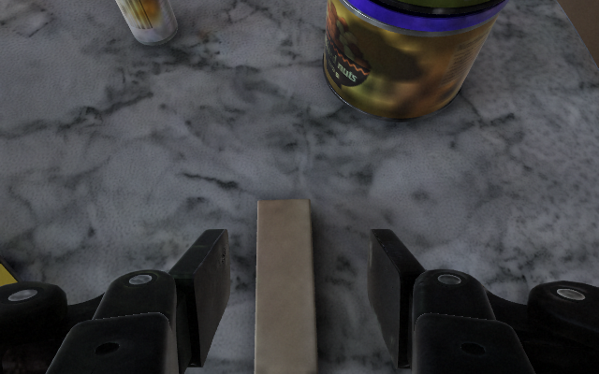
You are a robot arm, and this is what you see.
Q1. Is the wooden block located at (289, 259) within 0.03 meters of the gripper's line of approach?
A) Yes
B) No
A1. A

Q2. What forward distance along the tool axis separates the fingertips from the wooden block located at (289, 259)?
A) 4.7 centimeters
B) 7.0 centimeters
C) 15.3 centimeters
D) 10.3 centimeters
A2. A

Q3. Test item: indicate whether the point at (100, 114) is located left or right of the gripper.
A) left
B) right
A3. A

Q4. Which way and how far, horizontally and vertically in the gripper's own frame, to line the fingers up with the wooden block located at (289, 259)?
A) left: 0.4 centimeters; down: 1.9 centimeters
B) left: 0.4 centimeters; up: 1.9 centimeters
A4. A

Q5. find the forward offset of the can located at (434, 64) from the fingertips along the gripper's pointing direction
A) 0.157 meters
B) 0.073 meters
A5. B

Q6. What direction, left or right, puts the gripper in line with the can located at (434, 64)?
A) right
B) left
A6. A

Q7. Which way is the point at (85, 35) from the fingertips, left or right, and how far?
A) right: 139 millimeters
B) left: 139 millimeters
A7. B

